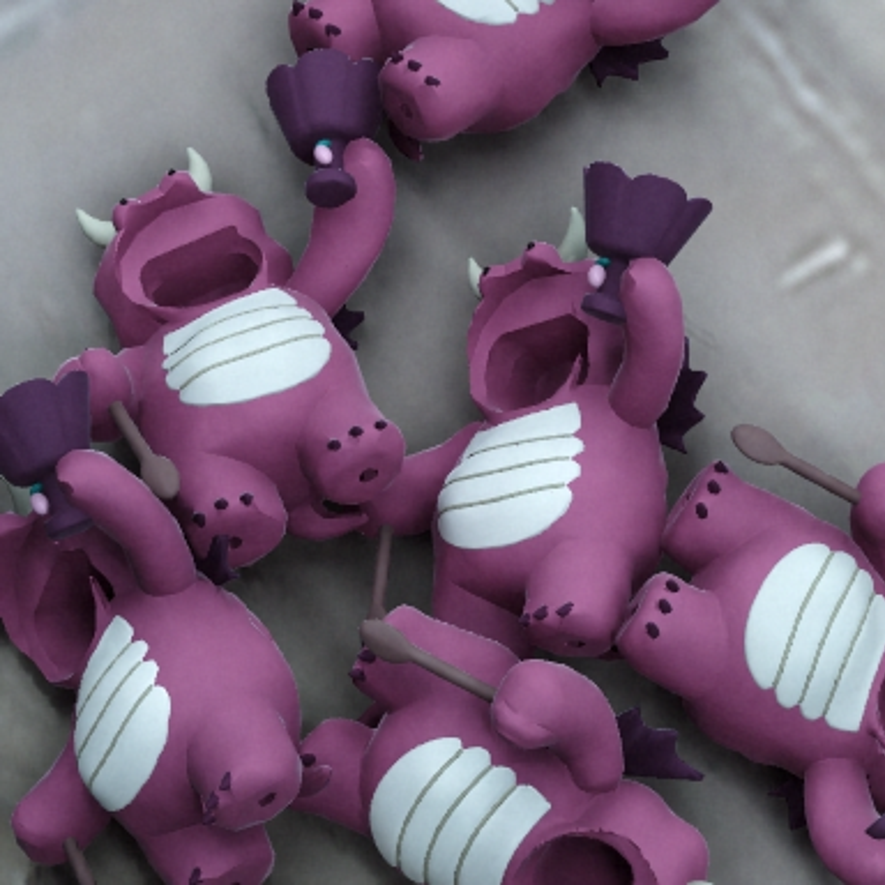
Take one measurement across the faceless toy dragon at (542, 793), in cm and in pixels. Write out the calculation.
Physical span ≈ 6.8 cm
Opposite edges: (345, 719), (709, 857)
Apparent span = √((709 − 345)² + (857 − 719)²) = 389 px
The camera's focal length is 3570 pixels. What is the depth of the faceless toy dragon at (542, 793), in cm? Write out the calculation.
Depth = focal length × physical span / apparent span = 3570 × 6.8 / 389 = 62.4 cm
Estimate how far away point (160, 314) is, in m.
0.628
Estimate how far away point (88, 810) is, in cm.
61.2
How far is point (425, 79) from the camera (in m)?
0.623
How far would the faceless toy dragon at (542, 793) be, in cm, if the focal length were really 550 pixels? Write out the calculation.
Depth = focal length × physical span / apparent span = 550 × 6.8 / 389 = 9.6 cm
